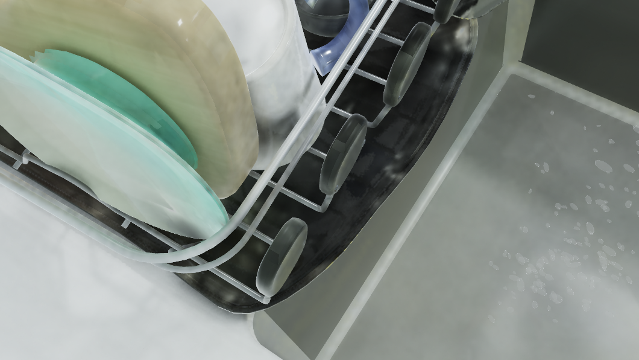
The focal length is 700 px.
The image puts the dish rack at pixel column 404, row 77 at a depth of 35.2 centimetres.
The z-distance from the camera to pixel column 135, row 271 is 46.9 centimetres.
Pixel column 350, row 106 is at a depth of 48.7 centimetres.
Seen from the camera, pixel column 55, row 110 lies at a depth of 34.4 centimetres.
Pixel column 618, row 262 is at a depth of 66.3 centimetres.
The distance between the camera and pixel column 377, row 112 comes out to 48.2 centimetres.
Between pixel column 217, row 162 and pixel column 18, row 345, the one lying at greater depth is pixel column 18, row 345.
